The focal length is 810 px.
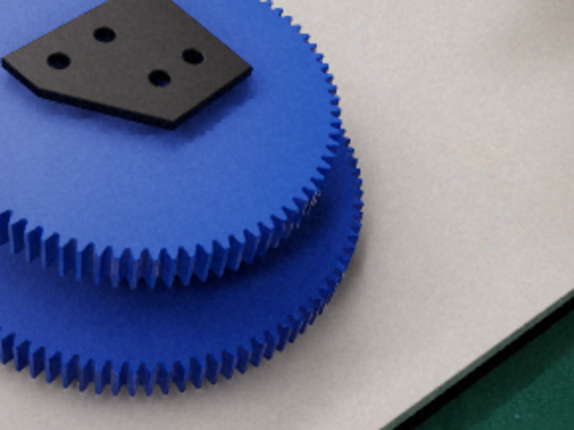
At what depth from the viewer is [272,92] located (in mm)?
241

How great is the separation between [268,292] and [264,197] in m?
0.035

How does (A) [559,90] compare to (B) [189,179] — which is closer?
(B) [189,179]

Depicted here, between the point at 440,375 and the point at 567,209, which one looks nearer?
the point at 440,375

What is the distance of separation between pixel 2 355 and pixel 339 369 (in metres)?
0.097

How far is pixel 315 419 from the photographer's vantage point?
0.235m

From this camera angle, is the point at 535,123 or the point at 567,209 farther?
the point at 535,123

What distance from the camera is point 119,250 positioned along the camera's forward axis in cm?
19.9

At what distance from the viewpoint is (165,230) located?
0.673 feet

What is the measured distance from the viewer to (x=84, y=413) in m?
0.222

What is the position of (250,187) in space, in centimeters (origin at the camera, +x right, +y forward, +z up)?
(-1.0, 21.9, 0.8)

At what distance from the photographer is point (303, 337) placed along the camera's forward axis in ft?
0.819

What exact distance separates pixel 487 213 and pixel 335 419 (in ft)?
0.333

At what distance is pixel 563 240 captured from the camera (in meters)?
0.295

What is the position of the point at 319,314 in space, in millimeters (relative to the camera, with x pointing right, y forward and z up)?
(10, 255, -30)

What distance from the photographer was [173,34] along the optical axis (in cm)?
23.8

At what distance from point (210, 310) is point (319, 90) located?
2.90 inches

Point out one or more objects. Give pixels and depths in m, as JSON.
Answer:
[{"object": "bracket plate", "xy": [127, 68], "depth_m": 0.226}, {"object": "small blue gear", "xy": [92, 161], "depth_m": 0.212}]
